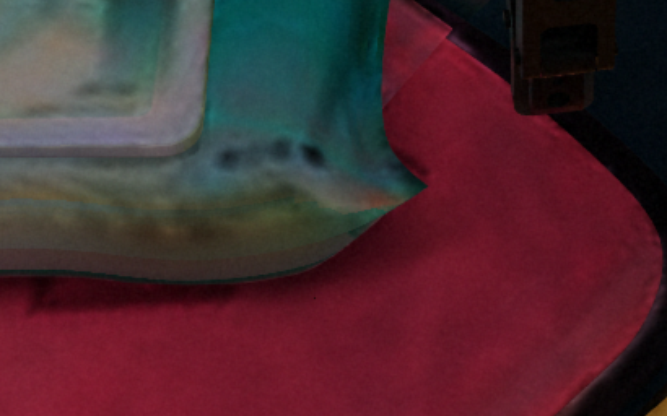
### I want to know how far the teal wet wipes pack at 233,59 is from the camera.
119.6 cm

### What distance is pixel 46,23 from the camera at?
120.2 cm

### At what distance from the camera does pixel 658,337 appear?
118.8 cm

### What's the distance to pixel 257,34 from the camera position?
120.0 cm

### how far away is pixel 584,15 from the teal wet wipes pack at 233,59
14.0 cm

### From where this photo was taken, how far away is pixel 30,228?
118.4 cm

